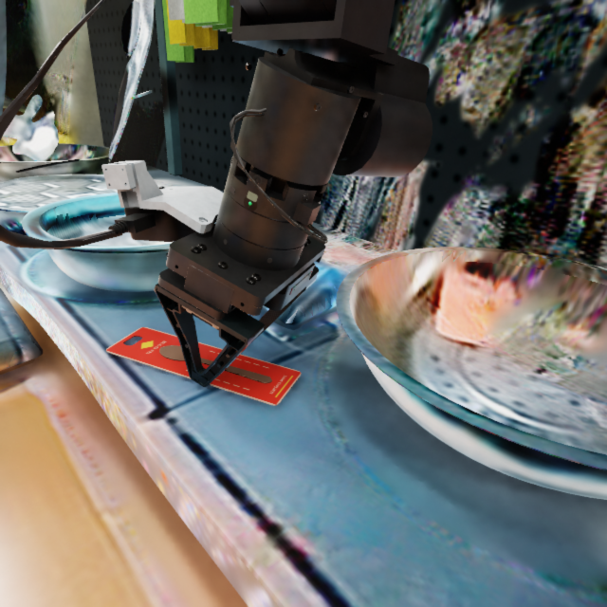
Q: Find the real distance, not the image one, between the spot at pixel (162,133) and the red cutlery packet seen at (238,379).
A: about 850 millimetres
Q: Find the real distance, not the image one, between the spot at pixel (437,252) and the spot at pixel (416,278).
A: about 31 millimetres
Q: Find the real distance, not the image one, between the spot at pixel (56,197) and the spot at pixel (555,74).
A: about 634 millimetres
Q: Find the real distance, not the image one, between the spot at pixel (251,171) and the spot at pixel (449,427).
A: about 166 millimetres
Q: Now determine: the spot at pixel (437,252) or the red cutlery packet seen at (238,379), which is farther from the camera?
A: the spot at pixel (437,252)
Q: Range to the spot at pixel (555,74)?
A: about 423 millimetres
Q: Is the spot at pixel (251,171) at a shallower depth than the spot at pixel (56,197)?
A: yes
